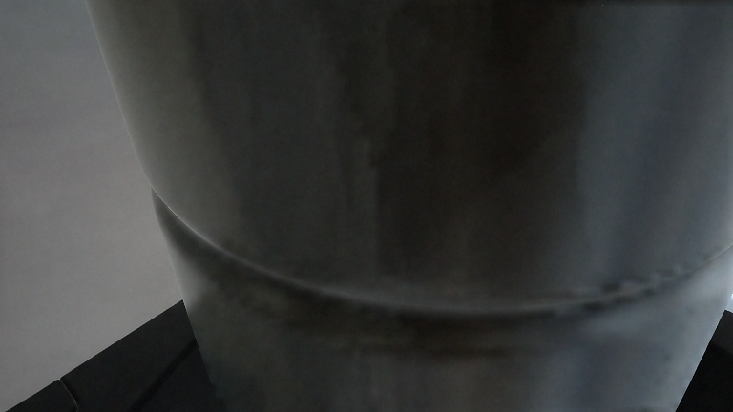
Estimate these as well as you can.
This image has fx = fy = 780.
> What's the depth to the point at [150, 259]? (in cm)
approximately 23.1 centimetres
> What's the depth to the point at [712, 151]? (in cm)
approximately 4.7 centimetres
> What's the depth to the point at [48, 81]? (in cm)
approximately 27.4 centimetres
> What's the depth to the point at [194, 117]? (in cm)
approximately 4.9 centimetres
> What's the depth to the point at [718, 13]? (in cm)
approximately 4.0 centimetres
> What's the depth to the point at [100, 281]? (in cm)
approximately 22.1 centimetres
